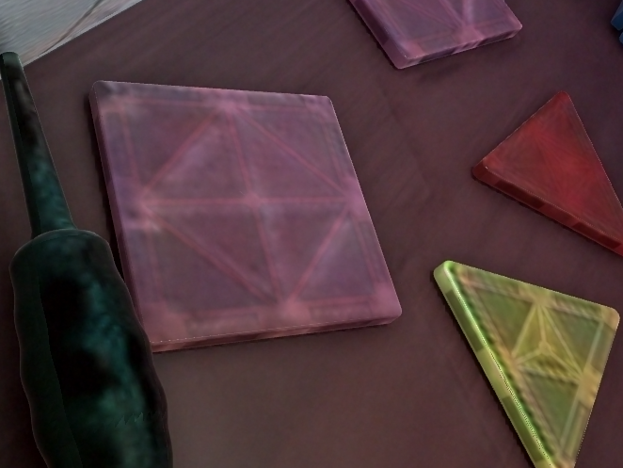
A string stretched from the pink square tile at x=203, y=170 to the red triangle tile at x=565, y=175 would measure 6 inches.
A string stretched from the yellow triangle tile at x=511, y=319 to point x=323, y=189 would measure 3 inches.
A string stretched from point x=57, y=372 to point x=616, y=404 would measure 7 inches.
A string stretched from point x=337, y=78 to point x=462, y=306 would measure 3 inches.
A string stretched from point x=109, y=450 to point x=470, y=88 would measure 8 inches.
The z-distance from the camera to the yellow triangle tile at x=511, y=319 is 9 inches.
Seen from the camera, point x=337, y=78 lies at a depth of 10 inches.
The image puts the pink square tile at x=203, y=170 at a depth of 8 inches.
